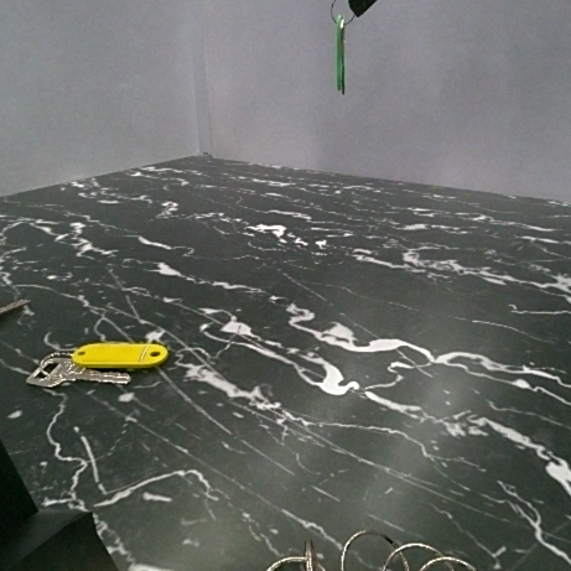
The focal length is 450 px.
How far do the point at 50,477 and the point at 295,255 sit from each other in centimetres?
25.3

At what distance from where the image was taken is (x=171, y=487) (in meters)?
0.163

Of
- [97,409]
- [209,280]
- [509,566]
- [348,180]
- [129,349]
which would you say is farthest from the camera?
[348,180]

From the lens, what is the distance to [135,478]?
0.167 metres

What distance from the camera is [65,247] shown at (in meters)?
0.399

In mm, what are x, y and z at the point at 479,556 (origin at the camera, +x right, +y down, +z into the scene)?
(63, 88, 138)

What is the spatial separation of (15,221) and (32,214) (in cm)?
2.3

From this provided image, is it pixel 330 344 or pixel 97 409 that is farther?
pixel 330 344

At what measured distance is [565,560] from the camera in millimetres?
137

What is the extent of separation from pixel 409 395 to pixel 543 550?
0.273 ft

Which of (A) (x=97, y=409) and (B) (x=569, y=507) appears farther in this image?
(A) (x=97, y=409)

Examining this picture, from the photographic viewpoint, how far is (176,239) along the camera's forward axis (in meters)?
0.415

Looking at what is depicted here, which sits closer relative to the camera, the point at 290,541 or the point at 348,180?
the point at 290,541

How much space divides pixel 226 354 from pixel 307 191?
14.55 inches

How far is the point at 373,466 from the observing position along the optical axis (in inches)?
6.77

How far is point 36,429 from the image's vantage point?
0.191 metres

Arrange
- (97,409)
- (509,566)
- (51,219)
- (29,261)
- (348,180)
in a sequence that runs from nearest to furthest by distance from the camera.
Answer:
(509,566) < (97,409) < (29,261) < (51,219) < (348,180)

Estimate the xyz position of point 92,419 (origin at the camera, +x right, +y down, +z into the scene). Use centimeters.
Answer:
(-8.8, 6.1, 19.7)

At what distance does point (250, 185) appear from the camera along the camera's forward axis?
1.990ft

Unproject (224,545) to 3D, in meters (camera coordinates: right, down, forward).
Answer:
(-0.020, 0.086, 0.141)

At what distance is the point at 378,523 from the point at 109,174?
652 mm

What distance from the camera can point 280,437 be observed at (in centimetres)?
18.6

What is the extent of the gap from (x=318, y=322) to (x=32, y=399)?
16.0 cm
